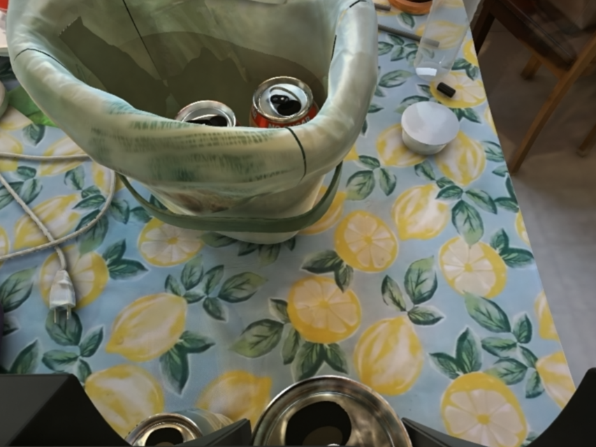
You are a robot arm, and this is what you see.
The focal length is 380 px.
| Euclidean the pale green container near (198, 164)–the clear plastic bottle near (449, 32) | 40.7 cm |
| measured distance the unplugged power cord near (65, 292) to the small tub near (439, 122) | 48.5 cm |
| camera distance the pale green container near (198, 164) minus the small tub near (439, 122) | -22.7 cm |
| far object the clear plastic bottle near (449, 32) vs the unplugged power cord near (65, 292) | the clear plastic bottle |
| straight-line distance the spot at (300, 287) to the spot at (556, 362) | 27.3 cm |
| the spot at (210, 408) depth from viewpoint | 36.0 cm |
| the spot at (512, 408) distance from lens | 35.6 cm |
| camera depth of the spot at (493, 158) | 50.2 cm |
